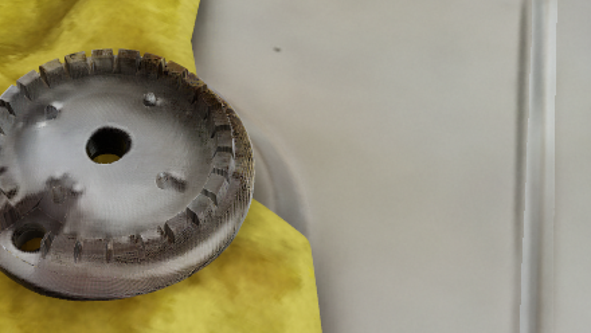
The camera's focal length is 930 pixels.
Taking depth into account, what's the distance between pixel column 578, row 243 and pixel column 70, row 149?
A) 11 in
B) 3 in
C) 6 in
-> C)
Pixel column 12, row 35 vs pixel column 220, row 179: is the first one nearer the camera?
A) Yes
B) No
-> B)
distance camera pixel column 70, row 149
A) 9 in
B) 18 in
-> A)
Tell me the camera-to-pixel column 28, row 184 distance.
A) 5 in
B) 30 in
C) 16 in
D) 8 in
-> D)
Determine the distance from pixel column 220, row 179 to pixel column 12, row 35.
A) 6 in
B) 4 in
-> B)
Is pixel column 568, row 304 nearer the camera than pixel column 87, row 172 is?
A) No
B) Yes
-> A)
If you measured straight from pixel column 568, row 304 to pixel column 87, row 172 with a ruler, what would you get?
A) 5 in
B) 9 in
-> A)
